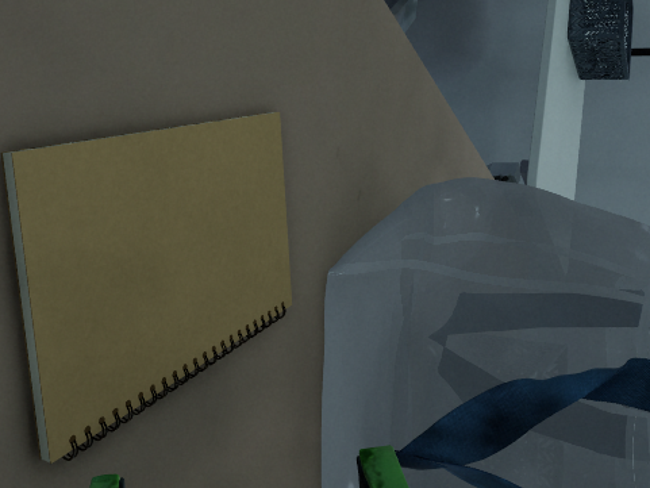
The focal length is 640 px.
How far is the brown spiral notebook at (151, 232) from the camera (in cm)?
34.7
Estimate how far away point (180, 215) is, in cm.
34.8
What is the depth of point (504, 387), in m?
0.441
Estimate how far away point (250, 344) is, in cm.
42.8
